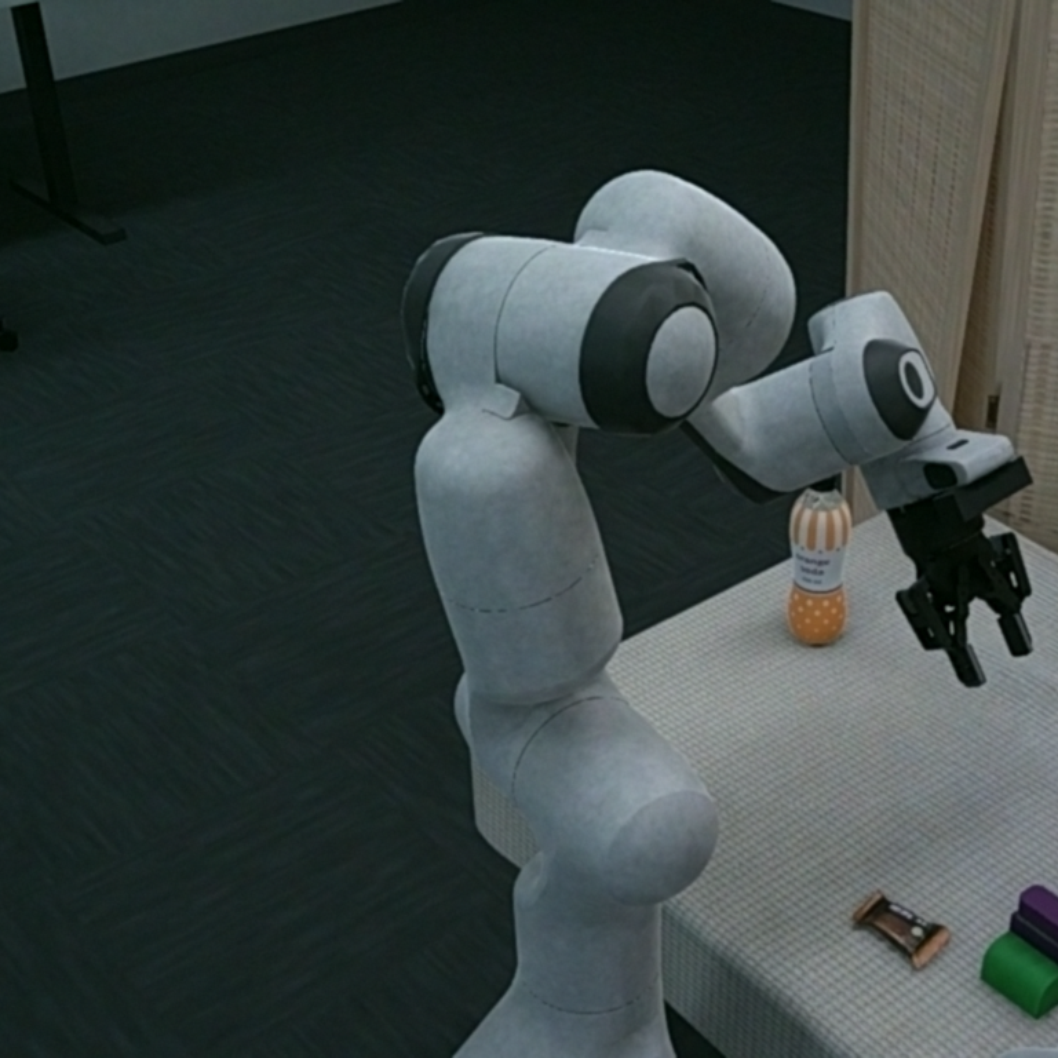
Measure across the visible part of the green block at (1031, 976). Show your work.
Real size ≈ 5.1 cm
Endpoints: (1020, 1009), (1040, 951)
Size in pixels = √((1040 - 1020)² + (1009 - 951)²) = 61 px
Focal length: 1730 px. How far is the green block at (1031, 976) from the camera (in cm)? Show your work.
Depth = focal length × real size / size in pixels = 1730 × 5.1 / 61 = 144.6 cm
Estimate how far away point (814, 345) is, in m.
1.477
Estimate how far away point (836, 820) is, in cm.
168.2
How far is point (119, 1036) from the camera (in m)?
2.417
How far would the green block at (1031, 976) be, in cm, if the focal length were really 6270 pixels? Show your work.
Depth = focal length × real size / size in pixels = 6270 × 5.1 / 61 = 524.2 cm
